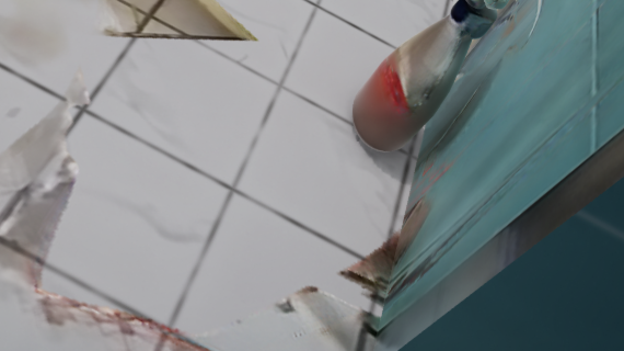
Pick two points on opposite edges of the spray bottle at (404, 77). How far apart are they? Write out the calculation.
Real span ≈ 7.0 cm
Opposite edges: (385, 59), (438, 108)
Span in pixels = √((438 − 385)² + (108 − 59)²) = 72 px
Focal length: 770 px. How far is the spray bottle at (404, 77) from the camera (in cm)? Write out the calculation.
Depth = focal length × real span / span in pixels = 770 × 7.0 / 72 = 74.9 cm
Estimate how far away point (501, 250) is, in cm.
49.7
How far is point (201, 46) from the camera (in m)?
0.78
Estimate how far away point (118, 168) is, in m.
0.65
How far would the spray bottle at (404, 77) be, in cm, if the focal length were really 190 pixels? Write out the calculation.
Depth = focal length × real span / span in pixels = 190 × 7.0 / 72 = 18.5 cm
